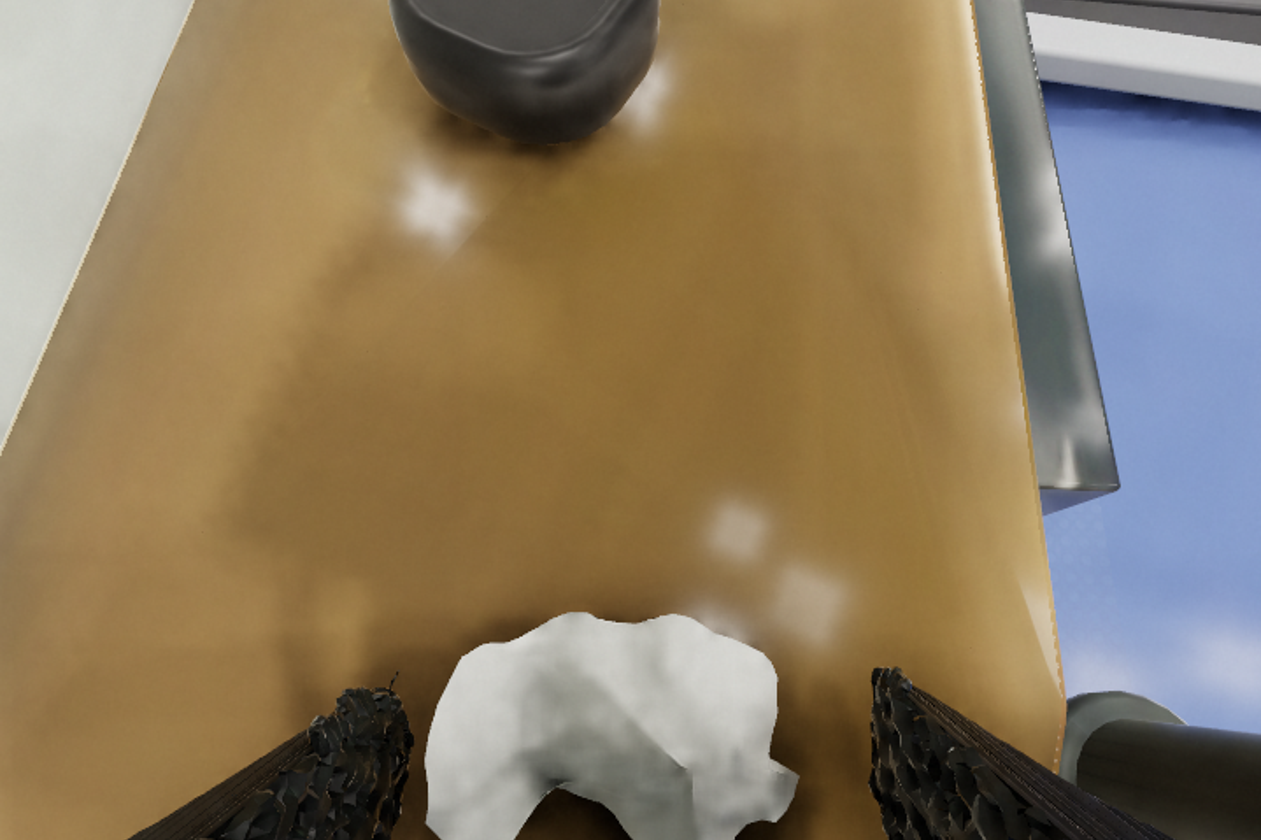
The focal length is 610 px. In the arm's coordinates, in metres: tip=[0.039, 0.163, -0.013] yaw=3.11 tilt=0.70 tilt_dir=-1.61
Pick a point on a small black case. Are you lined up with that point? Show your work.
Small black case: pixel (558, 51)
Going straight down, the gripper lands at: (639, 706)
Offset right in the image ≈ -0.016 m
Offset up in the image ≈ 0.127 m
Image right, in the arm's axes = (cos(yaw), sin(yaw)) = (cos(3.11), sin(3.11)) = (-1.000, 0.032)
Image up, in the arm's axes = (-sin(yaw), cos(yaw)) = (-0.032, -1.000)
Move = offset right × image right + offset up × image up = -0.016 × (-1.000, 0.032) + 0.127 × (-0.032, -1.000) = (0.012, -0.128) m
Goal = tip + move = (0.039, 0.163) + (0.012, -0.128) = (0.051, 0.035) m
Distance to move = √(0.012² + (-0.128)²) = 0.129 m
Lined up (within 0.02 m)? 0.129 ≥ 0.02, so no
